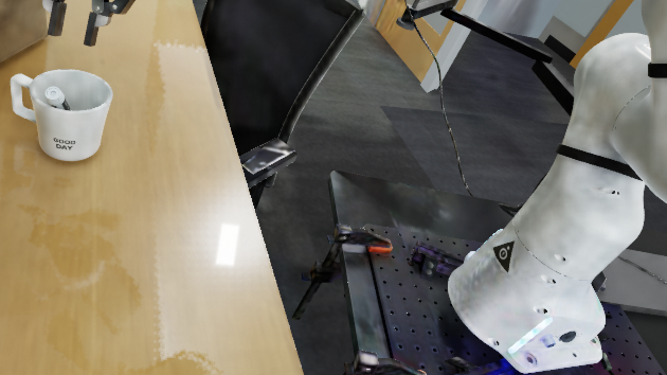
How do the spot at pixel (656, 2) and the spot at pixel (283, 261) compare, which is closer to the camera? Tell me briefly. The spot at pixel (656, 2) sits closer.
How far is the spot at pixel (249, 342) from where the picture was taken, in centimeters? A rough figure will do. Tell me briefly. 53 cm or so.
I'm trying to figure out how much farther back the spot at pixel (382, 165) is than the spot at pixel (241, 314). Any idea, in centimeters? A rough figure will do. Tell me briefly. The spot at pixel (382, 165) is 178 cm farther back.
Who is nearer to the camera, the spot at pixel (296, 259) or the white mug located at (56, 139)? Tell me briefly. Pretty sure it's the white mug located at (56, 139).
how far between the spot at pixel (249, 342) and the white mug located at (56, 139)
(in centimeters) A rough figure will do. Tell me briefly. The distance is about 34 cm.
